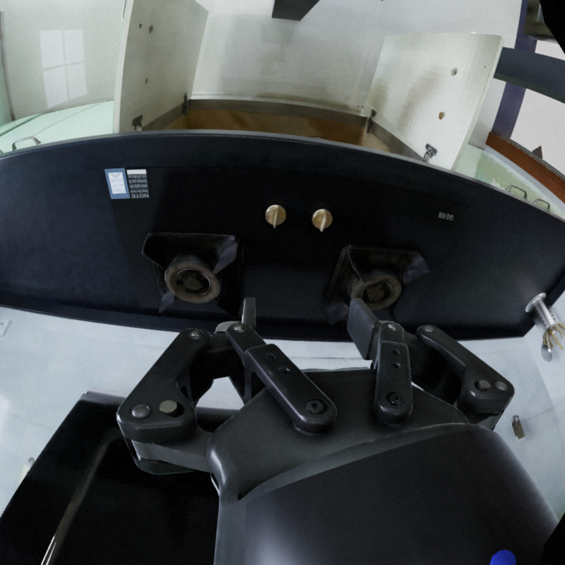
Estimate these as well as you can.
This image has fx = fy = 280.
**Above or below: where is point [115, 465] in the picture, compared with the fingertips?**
below

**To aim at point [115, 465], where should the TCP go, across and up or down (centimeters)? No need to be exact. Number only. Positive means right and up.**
(-27, -34)

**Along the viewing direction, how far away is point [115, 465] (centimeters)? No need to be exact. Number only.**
37

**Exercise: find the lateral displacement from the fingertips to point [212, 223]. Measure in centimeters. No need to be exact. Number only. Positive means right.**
-12

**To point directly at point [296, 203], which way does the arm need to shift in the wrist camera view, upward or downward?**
up

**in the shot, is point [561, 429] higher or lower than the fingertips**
lower

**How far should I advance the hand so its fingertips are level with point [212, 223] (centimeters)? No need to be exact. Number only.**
42

